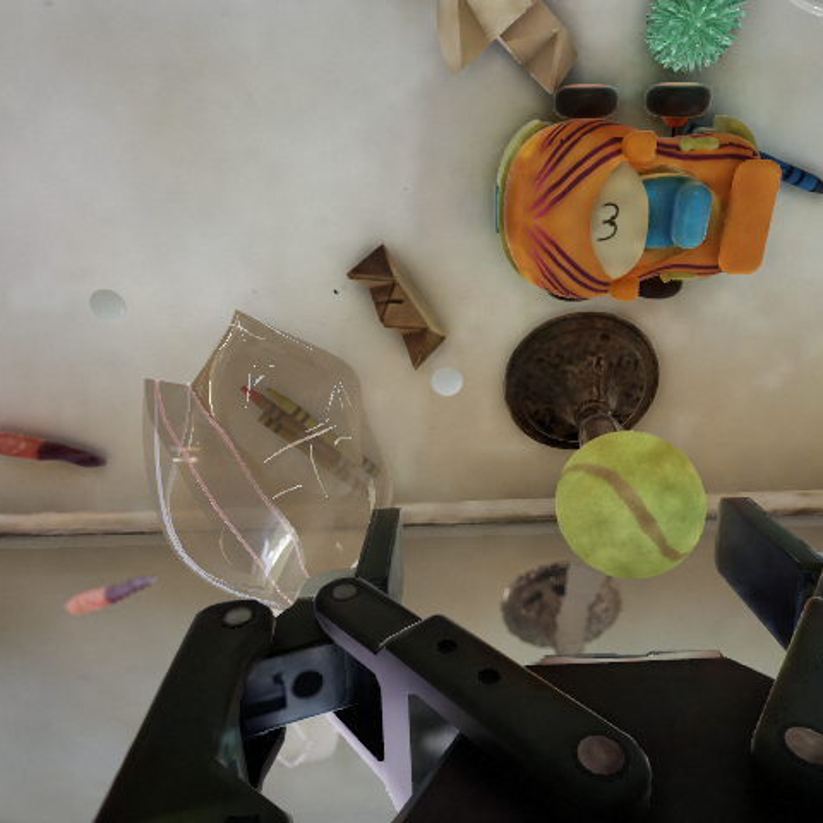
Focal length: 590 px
> how wide would u say the tennis ball at x=648, y=513 is
6.1 centimetres
> Tell me which of the dark candle stand and the clear plastic bag is more distant from the lens.
the dark candle stand
